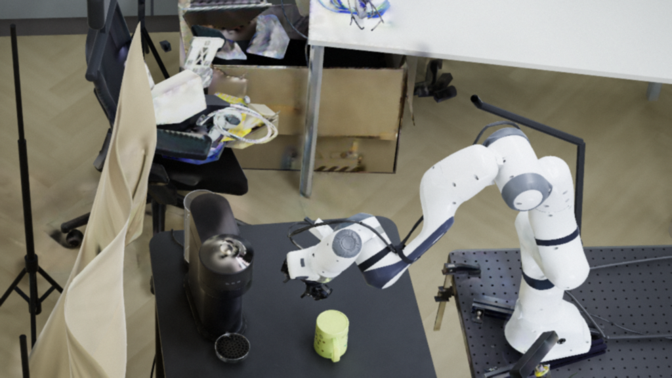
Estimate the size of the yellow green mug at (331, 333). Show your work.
Actual span: about 12.5 cm
Opposite edges: (329, 358), (334, 310)
Span in the image = sqrt((334 - 329)^2 + (358 - 310)^2) = 48 px
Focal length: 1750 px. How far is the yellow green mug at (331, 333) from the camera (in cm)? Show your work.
Depth = focal length * actual span / span in the image = 1750 * 12.5 / 48 = 455.7 cm
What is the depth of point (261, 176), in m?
6.069
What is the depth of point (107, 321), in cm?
421.3
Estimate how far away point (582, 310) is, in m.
4.623
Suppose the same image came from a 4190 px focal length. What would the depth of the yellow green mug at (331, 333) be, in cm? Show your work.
Depth = focal length * actual span / span in the image = 4190 * 12.5 / 48 = 1091.1 cm
